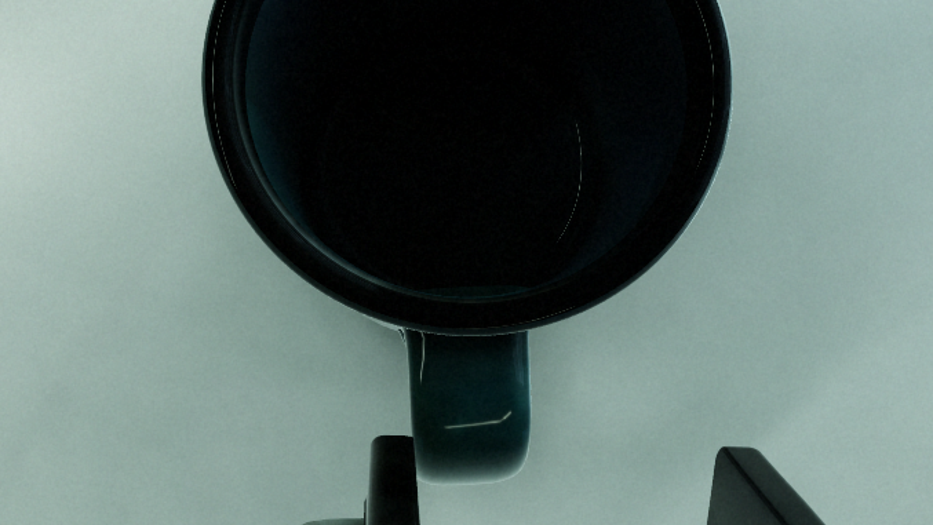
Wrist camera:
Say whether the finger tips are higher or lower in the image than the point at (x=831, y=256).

lower

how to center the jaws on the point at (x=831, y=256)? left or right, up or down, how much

right by 100 mm, up by 16 mm

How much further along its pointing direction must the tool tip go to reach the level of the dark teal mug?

123 mm

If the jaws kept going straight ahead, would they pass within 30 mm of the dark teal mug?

no

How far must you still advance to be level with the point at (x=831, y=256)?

116 mm

